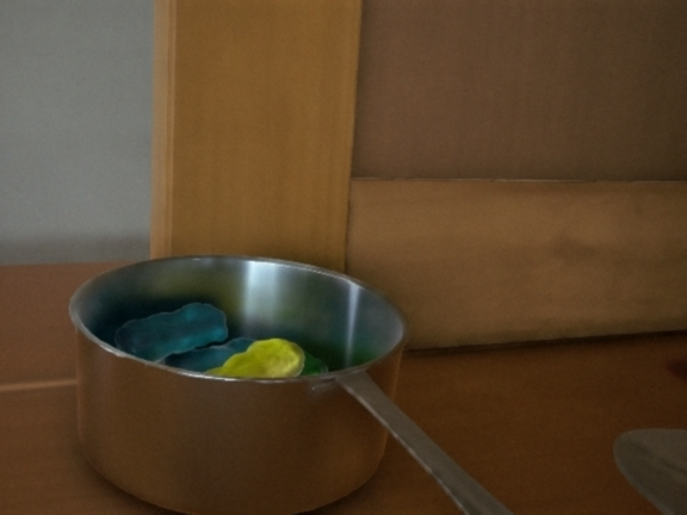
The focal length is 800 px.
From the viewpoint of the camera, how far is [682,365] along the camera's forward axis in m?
0.224

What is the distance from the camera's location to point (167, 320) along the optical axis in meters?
0.171

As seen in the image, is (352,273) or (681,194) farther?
(681,194)

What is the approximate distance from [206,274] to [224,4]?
5.9 centimetres

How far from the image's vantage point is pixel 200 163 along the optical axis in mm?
176

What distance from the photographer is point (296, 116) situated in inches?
7.17

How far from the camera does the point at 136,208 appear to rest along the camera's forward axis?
0.300 meters

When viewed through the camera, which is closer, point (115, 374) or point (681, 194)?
point (115, 374)

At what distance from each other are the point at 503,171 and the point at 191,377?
11.7cm

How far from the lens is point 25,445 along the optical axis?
149mm

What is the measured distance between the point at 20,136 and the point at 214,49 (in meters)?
0.134

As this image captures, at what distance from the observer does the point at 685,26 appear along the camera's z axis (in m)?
0.225

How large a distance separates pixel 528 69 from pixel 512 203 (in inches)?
1.35

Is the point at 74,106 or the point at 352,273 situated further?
the point at 74,106

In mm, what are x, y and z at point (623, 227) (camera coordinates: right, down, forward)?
(78, -8, 228)

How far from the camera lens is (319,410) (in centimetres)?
13.0

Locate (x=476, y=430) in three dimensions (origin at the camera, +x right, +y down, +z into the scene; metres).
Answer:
(0.029, 0.038, 0.175)
